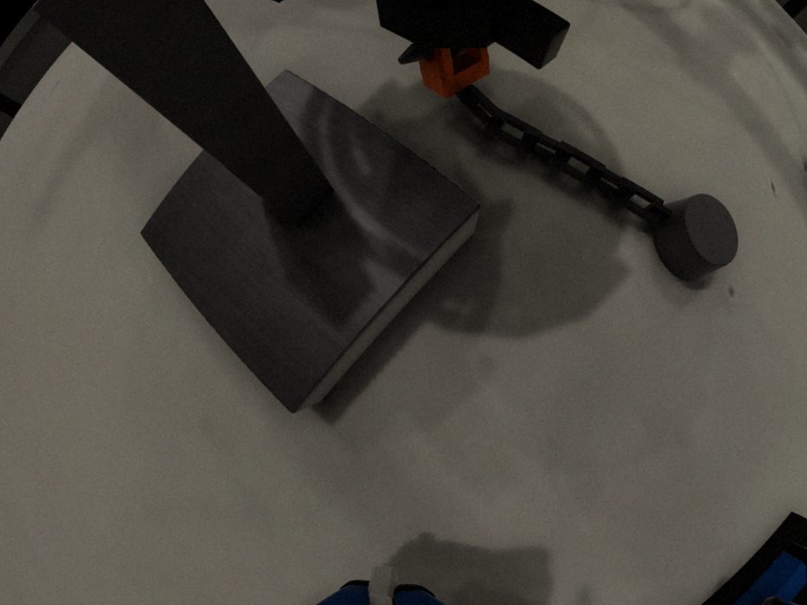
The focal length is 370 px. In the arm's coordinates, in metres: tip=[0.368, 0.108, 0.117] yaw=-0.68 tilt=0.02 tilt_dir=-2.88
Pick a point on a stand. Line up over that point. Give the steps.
Stand: at (281, 280)
Going straight down, the gripper lands at: (440, 507)
Error right in the image ~ -0.048 m
Error up in the image ~ 0.080 m
Image right, in the arm's axes = (cos(yaw), sin(yaw)) = (cos(-0.68), sin(-0.68)) = (0.778, -0.629)
Image up, in the arm's axes = (-sin(yaw), cos(yaw)) = (0.629, 0.778)
Move = error right * image right + error up * image up = -0.048 * (0.778, -0.629) + 0.080 * (0.629, 0.778) = (0.013, 0.092) m
Goal = tip + move = (0.368, 0.108) + (0.013, 0.092) = (0.381, 0.200) m
Length of the move = sqrt(0.013**2 + 0.092**2) = 0.093 m
Lined up already (within 0.02 m)? 0.093 >= 0.02, so no
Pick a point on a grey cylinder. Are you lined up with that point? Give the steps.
Grey cylinder: at (688, 232)
Going straight down, the gripper lands at: (440, 507)
Error right in the image ~ 0.091 m
Error up in the image ~ 0.103 m
Image right, in the arm's axes = (cos(yaw), sin(yaw)) = (cos(-0.68), sin(-0.68)) = (0.778, -0.629)
Image up, in the arm's axes = (-sin(yaw), cos(yaw)) = (0.629, 0.778)
Move = error right * image right + error up * image up = 0.091 * (0.778, -0.629) + 0.103 * (0.629, 0.778) = (0.136, 0.023) m
Goal = tip + move = (0.368, 0.108) + (0.136, 0.023) = (0.504, 0.131) m
Length of the move = sqrt(0.136**2 + 0.023**2) = 0.138 m
Lined up (within 0.02 m)? 0.138 >= 0.02, so no
